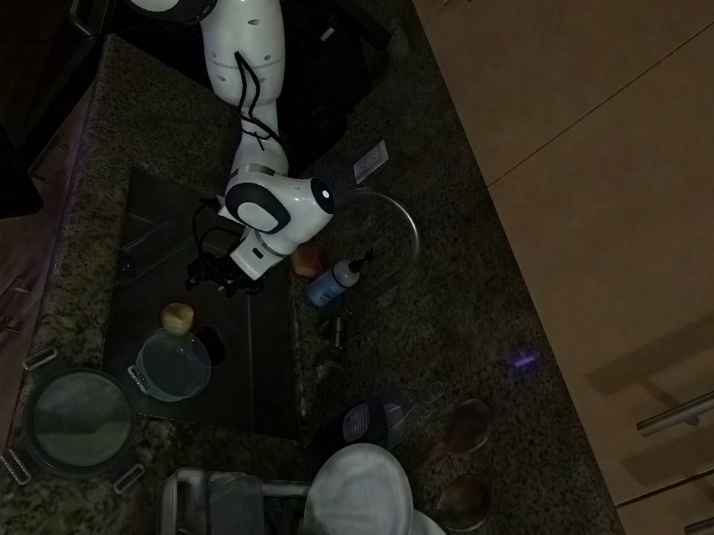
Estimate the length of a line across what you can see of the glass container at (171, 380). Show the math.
Actual size ≈ 14.3 cm
Opposite edges: (158, 329), (189, 397)
Size in the image = √((189 − 158)² + (397 − 329)²) = 75 px
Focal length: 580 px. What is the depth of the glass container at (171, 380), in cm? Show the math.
Depth = focal length × actual size / size in the image = 580 × 14.3 / 75 = 110.6 cm
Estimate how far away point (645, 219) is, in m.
0.59
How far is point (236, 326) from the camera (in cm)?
133.0
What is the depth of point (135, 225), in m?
1.28
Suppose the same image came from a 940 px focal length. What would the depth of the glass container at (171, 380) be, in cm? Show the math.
Depth = focal length × actual size / size in the image = 940 × 14.3 / 75 = 179.2 cm
